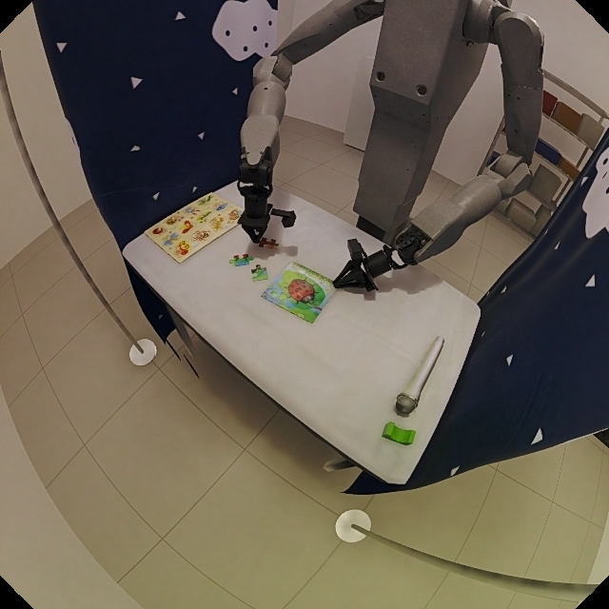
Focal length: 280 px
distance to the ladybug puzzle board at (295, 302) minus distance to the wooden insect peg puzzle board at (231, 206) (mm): -203
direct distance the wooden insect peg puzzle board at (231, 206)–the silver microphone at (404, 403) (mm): 799
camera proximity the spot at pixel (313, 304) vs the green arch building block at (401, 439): green arch building block at (401, 439)
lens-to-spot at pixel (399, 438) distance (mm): 511
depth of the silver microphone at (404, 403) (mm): 524
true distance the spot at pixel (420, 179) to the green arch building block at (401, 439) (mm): 743
